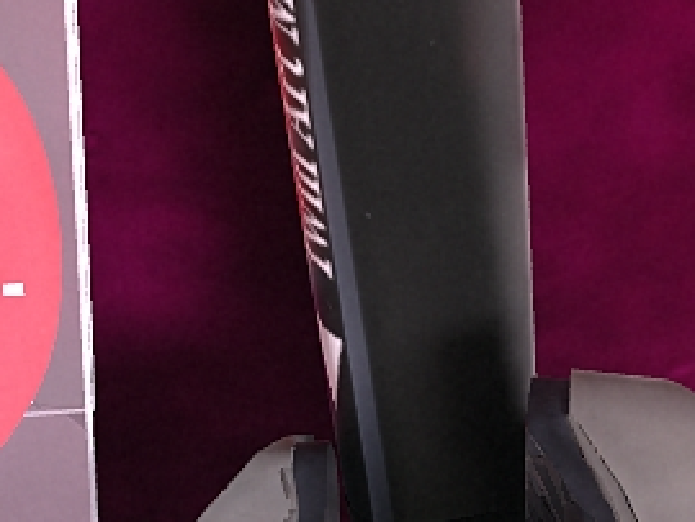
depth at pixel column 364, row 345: 11.7cm
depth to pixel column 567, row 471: 9.8cm
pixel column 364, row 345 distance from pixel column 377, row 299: 0.4cm
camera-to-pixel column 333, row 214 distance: 11.0cm
